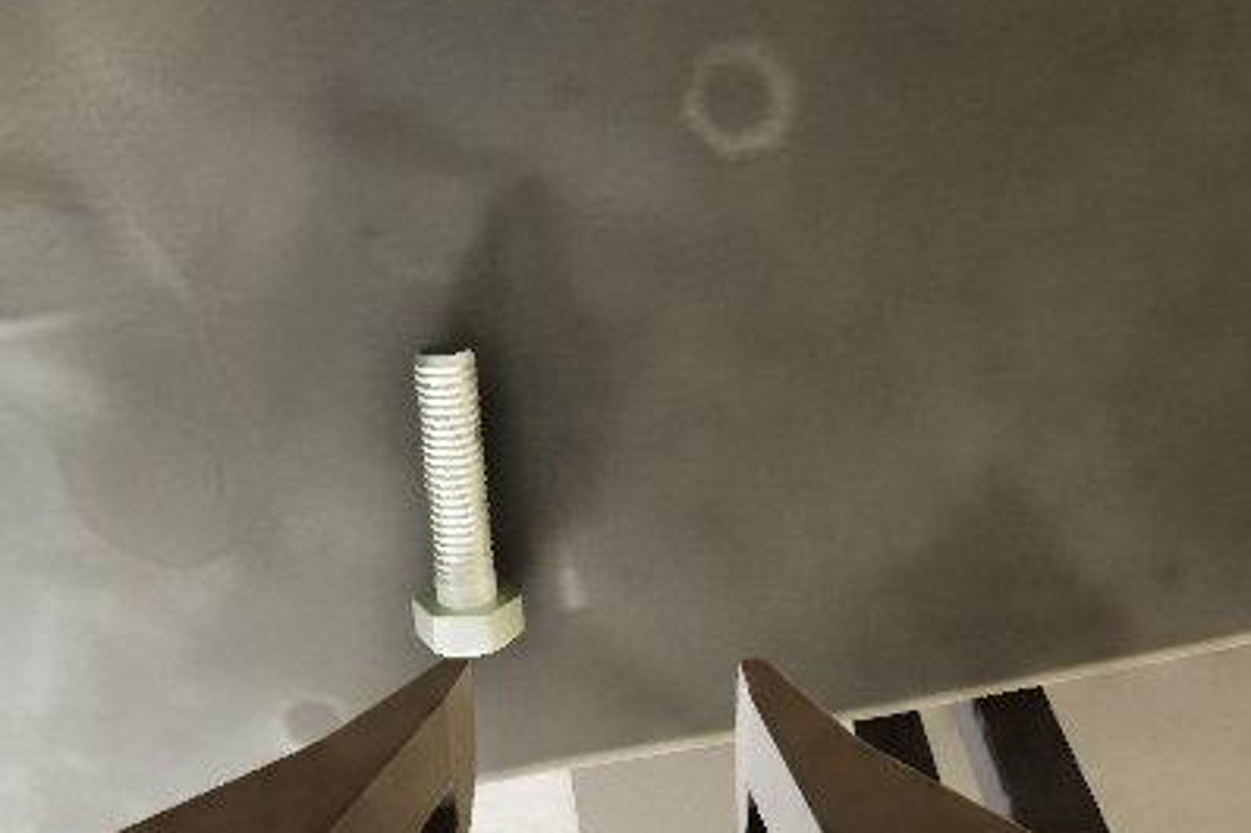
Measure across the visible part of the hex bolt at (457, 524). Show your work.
Physical size ≈ 4.4 cm
Opposite edges: (435, 345), (473, 653)
Size in the image = √((473 - 435)² + (653 - 345)²) = 310 px
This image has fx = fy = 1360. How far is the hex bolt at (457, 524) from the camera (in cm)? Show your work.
Distance from the camera = focal length · physical size / size in the image = 1360 · 4.4 / 310 = 19.3 cm
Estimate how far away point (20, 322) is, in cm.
18.7
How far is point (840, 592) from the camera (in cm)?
20.5
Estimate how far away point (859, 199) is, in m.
0.180
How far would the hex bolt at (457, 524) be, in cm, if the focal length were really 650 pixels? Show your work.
Distance from the camera = focal length · physical size / size in the image = 650 · 4.4 / 310 = 9.2 cm
